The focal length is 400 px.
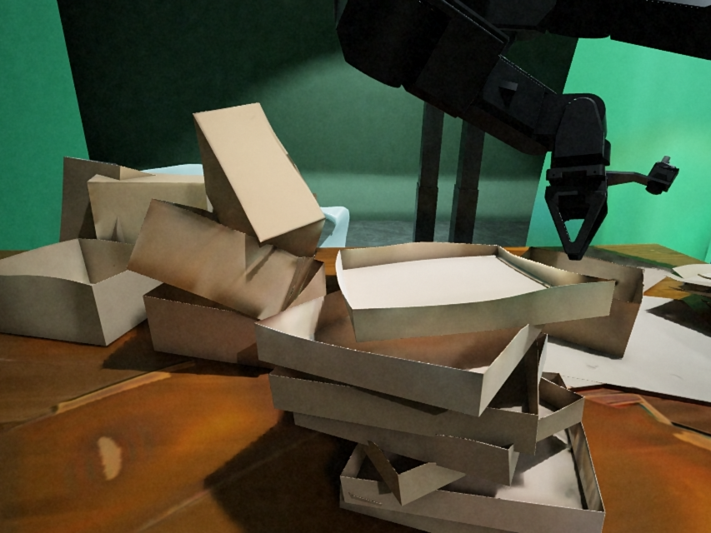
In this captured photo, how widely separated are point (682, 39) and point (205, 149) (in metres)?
0.710

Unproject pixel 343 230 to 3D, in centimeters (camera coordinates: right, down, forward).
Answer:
(-3.9, -13.1, 145.0)

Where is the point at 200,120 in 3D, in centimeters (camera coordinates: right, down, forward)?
(-15.0, -14.3, 40.2)

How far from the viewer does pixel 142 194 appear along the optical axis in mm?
595

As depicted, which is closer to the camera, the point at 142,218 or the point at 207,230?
the point at 207,230

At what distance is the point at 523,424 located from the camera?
0.196m

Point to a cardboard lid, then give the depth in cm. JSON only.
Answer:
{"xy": [481, 286], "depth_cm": 27.8}

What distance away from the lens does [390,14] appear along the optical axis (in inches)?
15.67

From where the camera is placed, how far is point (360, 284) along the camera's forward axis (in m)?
0.314

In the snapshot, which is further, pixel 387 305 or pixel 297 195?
pixel 297 195

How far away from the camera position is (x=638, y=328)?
1.696 ft

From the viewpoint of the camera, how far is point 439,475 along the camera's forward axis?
0.230 metres

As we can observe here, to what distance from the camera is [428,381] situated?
18.6cm

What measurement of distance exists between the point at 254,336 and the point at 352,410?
0.677 ft

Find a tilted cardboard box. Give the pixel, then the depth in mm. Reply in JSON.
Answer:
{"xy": [239, 196], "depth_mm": 383}

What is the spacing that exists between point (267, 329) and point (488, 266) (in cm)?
19.2

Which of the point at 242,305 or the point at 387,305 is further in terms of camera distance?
the point at 242,305

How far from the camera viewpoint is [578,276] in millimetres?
248

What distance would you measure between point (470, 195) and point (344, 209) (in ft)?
2.009
